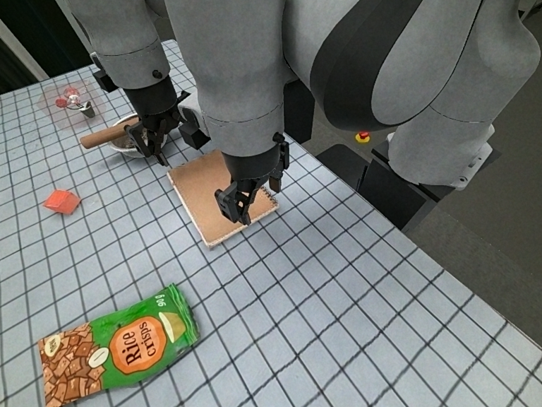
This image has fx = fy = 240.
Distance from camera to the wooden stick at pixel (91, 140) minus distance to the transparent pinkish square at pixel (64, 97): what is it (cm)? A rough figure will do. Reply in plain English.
Depth difference is -8 centimeters.
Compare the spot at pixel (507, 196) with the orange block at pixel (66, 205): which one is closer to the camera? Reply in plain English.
The orange block at pixel (66, 205) is the nearer one.
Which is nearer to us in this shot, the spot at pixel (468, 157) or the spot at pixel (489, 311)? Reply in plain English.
The spot at pixel (489, 311) sits closer.
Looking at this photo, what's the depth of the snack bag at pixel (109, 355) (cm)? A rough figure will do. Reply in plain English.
The camera is 32 centimeters from the snack bag at pixel (109, 355).
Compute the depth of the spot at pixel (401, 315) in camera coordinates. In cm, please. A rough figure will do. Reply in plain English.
The spot at pixel (401, 315) sits about 36 centimeters away.
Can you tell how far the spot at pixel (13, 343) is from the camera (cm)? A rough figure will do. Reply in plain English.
I'd say 36 centimeters.
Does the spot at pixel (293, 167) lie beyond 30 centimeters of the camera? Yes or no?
yes
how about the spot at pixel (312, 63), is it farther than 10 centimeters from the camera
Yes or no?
yes
